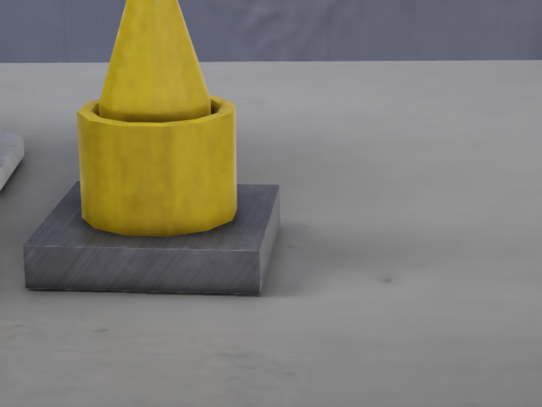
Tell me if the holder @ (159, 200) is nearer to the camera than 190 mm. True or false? False.
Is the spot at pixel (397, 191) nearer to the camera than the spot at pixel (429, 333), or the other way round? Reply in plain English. When the spot at pixel (429, 333) and the spot at pixel (397, 191) are compared by distance to the camera, the closer is the spot at pixel (429, 333).
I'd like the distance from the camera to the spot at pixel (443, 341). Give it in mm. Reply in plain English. The distance from the camera to the spot at pixel (443, 341) is 323 mm.
